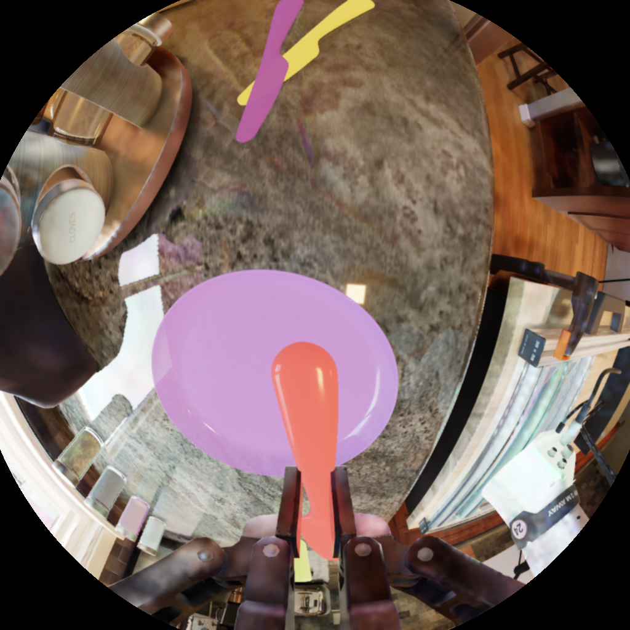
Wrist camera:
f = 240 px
Would the gripper have to move left or right to meet the purple knife at (258, 106)? Answer: left
After going 4 centimeters forward, am I still short of the purple knife at (258, 106)? Write 1 for yes and 0 for no. Answer: 1
the yellow knife at (308, 53) relative to the jaws, all three axes please
[cm] Use signs: + is right and down and forward. Answer: -0.5, -25.8, 4.9
In the tool frame, what's the up-or-down component of the offset to the purple knife at (258, 106) from the tool axis? [cm] Use signs: + is down. Answer: -20.2
